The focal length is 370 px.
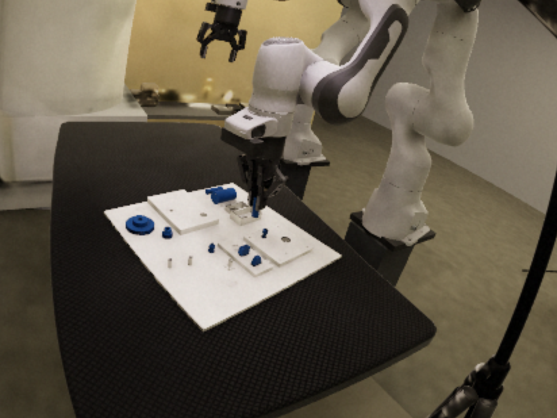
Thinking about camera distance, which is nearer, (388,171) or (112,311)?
(112,311)

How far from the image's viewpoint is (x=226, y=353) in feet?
1.707

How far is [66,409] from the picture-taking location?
3.184ft

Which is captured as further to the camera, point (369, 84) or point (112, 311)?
point (369, 84)

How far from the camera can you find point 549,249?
1.002 ft

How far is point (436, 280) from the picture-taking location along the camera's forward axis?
213.9cm

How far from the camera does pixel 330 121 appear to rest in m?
0.608

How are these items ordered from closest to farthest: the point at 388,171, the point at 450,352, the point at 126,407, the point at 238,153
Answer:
the point at 126,407 → the point at 388,171 → the point at 238,153 → the point at 450,352

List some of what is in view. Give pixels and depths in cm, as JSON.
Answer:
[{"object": "white board", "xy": [218, 279], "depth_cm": 65.7}]

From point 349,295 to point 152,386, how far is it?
1.361 feet

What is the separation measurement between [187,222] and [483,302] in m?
2.004

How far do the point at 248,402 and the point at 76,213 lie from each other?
548 mm

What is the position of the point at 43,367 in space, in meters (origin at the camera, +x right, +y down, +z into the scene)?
(-0.864, 0.594, 1.073)

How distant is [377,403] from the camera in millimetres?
1281

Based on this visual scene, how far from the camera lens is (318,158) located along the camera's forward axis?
52.14 inches

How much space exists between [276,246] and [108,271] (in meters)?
0.347

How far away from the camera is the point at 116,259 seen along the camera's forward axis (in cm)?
64.2

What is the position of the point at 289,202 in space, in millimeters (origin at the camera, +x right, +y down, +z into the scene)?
(32, -19, 1008)
